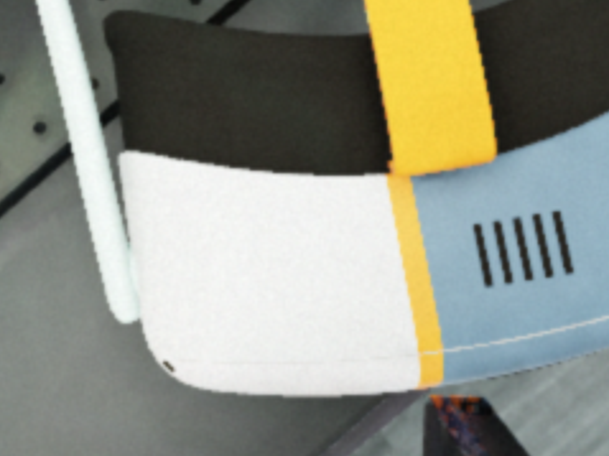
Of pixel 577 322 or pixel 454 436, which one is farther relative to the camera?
pixel 577 322

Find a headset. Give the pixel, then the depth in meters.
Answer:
(375, 271), 0.202 meters

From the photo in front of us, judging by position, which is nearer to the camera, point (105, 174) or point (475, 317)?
point (475, 317)

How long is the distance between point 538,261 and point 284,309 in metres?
0.064

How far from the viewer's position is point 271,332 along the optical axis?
201 millimetres

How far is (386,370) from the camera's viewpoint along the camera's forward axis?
0.202 meters

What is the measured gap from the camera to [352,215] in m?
0.204

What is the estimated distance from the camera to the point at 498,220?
204 millimetres

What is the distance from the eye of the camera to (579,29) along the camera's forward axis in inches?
8.49

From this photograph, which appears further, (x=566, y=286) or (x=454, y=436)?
(x=566, y=286)

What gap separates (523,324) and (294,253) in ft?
0.194

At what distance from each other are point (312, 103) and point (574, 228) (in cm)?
7.3

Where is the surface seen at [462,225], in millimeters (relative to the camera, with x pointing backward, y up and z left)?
(-204, 1, -39)

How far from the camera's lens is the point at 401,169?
0.198 meters

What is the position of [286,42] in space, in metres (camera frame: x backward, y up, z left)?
(-0.211, 0.049, 0.005)

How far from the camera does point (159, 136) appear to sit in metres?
0.218

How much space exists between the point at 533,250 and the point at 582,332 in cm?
2.4

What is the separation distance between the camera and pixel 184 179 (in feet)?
0.691
